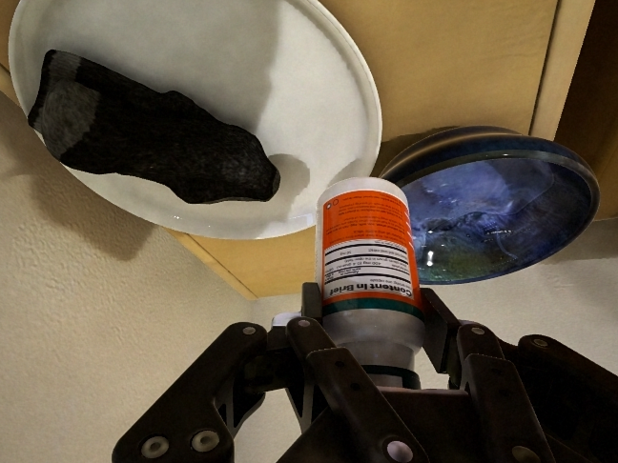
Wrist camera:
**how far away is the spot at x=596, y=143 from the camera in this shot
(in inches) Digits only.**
14.7

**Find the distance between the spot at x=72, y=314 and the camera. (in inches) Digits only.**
15.2

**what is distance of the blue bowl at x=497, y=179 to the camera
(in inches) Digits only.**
12.6

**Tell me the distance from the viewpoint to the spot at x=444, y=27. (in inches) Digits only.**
8.8

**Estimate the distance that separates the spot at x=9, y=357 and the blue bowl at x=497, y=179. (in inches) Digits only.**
18.7

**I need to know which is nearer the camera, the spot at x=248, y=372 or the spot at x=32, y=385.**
spot at x=248, y=372

